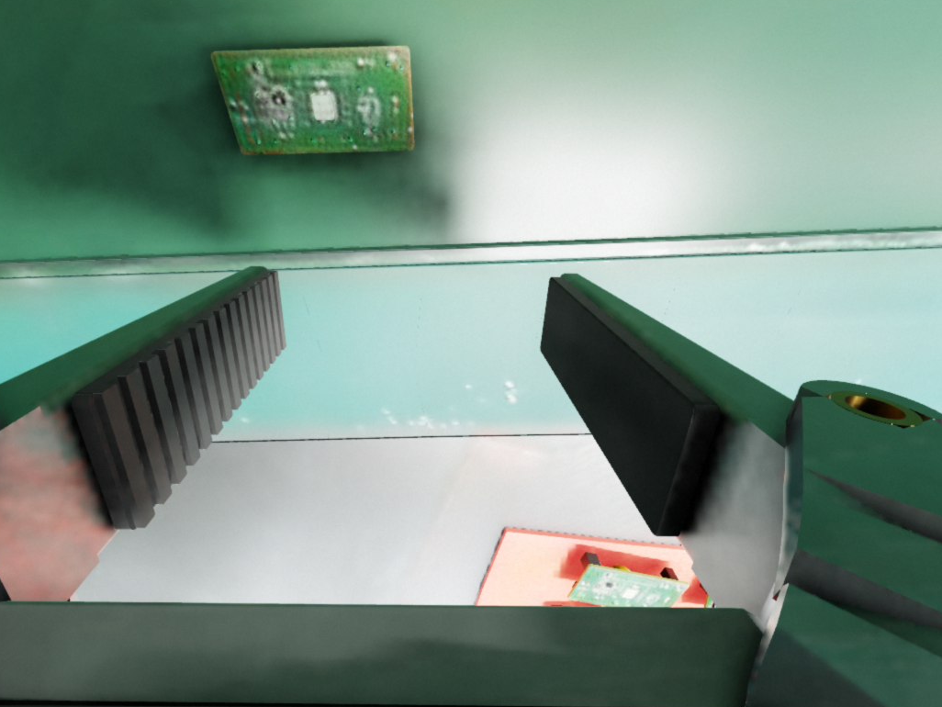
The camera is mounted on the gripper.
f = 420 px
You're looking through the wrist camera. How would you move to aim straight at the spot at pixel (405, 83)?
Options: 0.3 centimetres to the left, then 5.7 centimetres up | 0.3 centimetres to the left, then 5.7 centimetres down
0.3 centimetres to the left, then 5.7 centimetres up
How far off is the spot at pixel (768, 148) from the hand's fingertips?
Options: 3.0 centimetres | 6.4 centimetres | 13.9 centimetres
13.9 centimetres
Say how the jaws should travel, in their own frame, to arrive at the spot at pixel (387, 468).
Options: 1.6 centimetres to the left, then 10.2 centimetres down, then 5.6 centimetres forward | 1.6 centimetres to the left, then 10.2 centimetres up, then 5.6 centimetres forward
1.6 centimetres to the left, then 10.2 centimetres down, then 5.6 centimetres forward
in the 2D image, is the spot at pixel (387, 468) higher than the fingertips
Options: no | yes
no
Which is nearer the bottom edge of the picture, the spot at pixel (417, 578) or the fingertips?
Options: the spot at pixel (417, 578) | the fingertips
the spot at pixel (417, 578)
